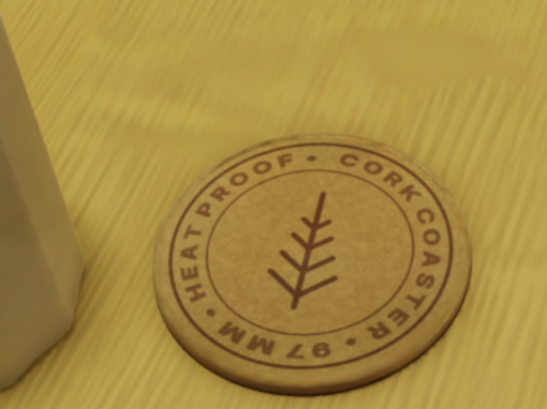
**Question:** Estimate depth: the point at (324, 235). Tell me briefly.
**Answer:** Somewhere near 15.5 inches.

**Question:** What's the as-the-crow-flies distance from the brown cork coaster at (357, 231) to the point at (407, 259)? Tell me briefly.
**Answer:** Roughly 0.7 inches.

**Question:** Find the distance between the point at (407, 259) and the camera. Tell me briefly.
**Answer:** Approximately 15.2 inches.

